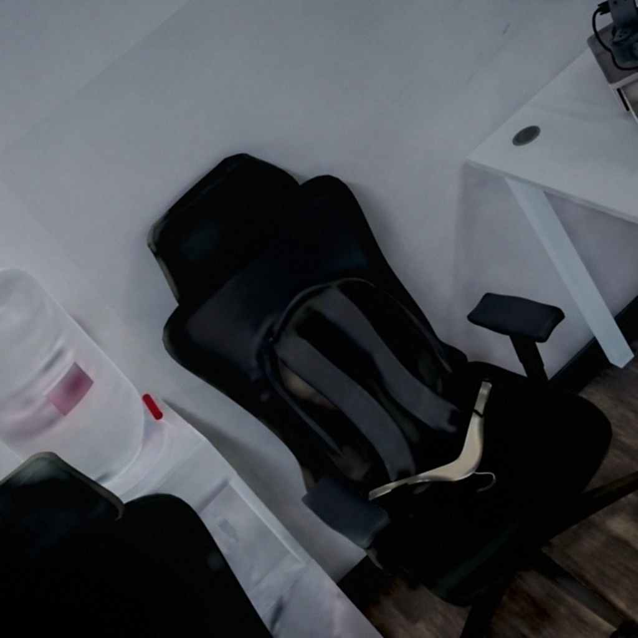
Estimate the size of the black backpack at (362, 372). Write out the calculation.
Actual size ≈ 42.7 cm
Edge pixels: (299, 293), (422, 447)
Apparent size = √((422 - 299)² + (447 - 293)²) = 197 px
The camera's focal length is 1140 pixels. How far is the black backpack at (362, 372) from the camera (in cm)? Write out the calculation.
Distance = focal length × actual size / apparent size = 1140 × 42.7 / 197 = 247.1 cm
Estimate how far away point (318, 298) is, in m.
2.376
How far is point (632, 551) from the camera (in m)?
2.565
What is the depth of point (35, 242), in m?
2.286
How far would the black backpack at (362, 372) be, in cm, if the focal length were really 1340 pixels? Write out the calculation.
Distance = focal length × actual size / apparent size = 1340 × 42.7 / 197 = 290.4 cm
